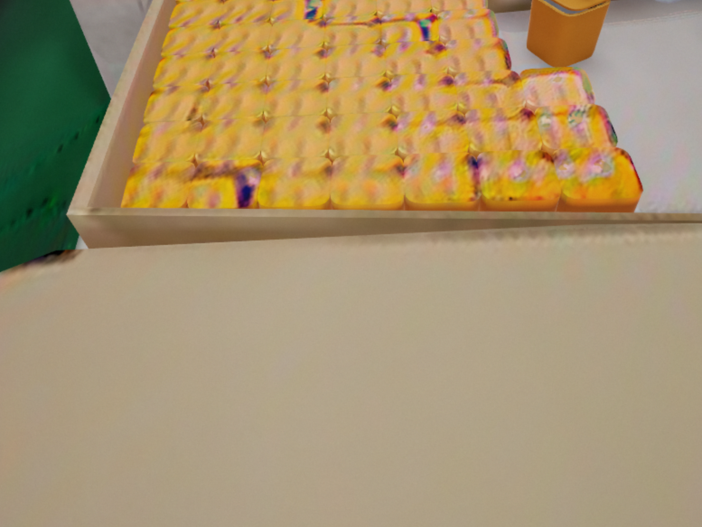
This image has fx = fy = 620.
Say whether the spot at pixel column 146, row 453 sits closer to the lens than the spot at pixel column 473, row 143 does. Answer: Yes
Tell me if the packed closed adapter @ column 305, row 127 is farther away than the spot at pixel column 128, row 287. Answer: Yes
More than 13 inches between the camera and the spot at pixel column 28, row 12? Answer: Yes
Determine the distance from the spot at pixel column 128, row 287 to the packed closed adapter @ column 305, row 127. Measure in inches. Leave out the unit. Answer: 4.6
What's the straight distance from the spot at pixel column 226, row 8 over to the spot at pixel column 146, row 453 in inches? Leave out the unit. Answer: 10.9
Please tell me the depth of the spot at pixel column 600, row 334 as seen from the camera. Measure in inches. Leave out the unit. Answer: 7.8
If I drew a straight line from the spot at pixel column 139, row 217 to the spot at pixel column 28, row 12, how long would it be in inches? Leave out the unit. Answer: 16.1
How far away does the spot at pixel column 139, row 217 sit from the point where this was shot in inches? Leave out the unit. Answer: 9.1
